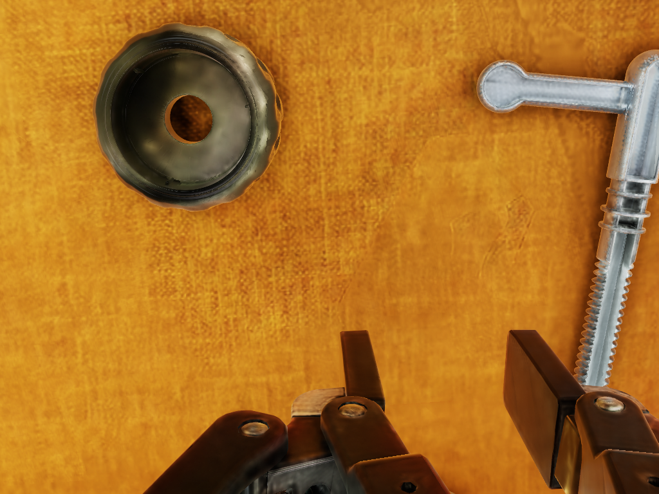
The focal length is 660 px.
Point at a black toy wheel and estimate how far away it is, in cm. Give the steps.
Pixel: (152, 94)
Endpoints: (120, 49), (253, 183)
Size in the image = sqrt((253 - 120)^2 + (183 - 49)^2) = 189 px
True size ≈ 5.6 cm
Depth = focal length * true size / size in the image = 660 * 5.6 / 189 = 19.6 cm
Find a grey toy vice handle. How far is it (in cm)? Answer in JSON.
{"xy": [625, 206], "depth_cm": 23.5}
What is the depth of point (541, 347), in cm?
15.7
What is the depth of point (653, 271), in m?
0.249
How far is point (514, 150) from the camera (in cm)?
23.8
